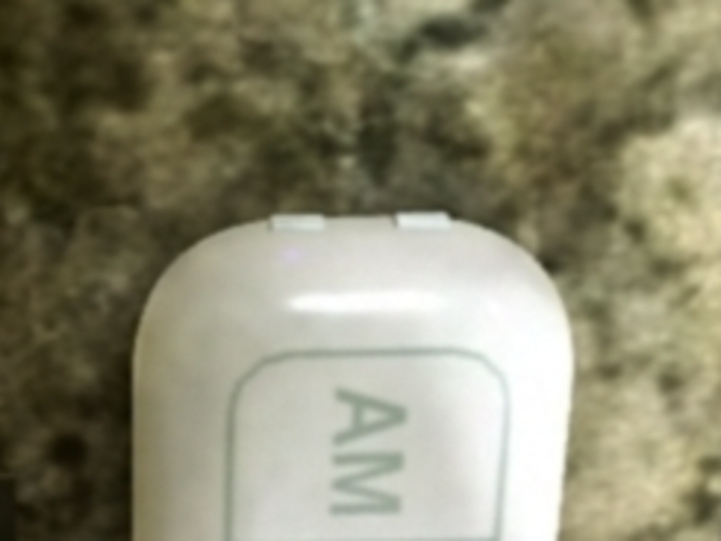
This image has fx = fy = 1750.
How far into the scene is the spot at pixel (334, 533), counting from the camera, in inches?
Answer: 6.9 in.
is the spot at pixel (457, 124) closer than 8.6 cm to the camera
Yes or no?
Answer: No.
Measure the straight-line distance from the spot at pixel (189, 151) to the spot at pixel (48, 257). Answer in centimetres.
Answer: 1.9 cm.
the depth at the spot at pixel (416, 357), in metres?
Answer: 0.170 m.
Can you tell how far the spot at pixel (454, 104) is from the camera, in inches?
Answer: 7.3 in.
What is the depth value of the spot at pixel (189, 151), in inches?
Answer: 7.2 in.
